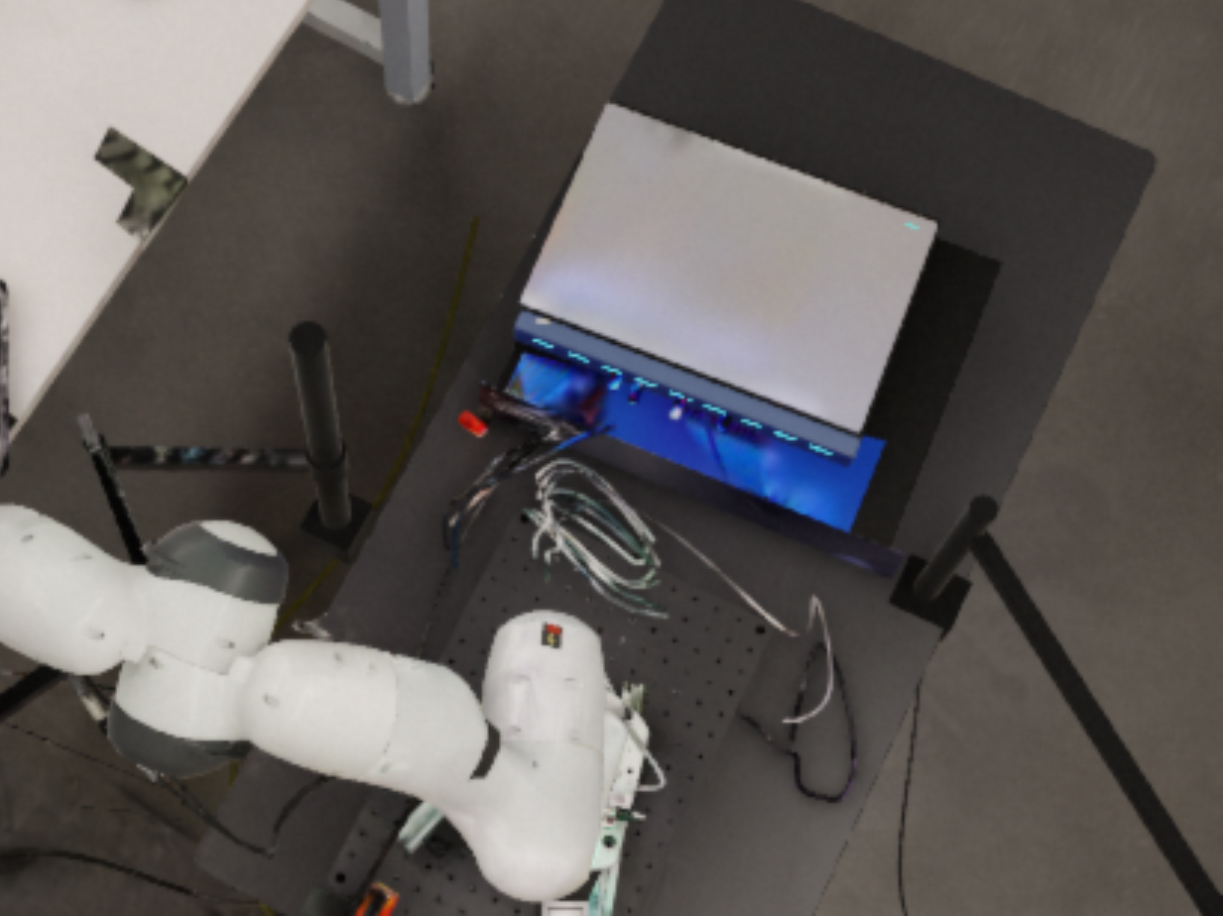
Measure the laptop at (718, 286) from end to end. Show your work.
Real size ≈ 38.6 cm
Opposite edges: (553, 226), (893, 350)
Size in pixels = sqrt((893 - 553)^2 + (350 - 226)^2) = 362 px
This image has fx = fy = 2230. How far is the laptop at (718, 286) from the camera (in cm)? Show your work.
Depth = focal length * real size / size in pixels = 2230 * 38.6 / 362 = 237.8 cm
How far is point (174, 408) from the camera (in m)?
3.266
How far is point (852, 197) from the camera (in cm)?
241.5
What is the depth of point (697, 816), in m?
2.319
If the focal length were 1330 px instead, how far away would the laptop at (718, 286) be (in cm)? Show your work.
Depth = focal length * real size / size in pixels = 1330 * 38.6 / 362 = 141.8 cm
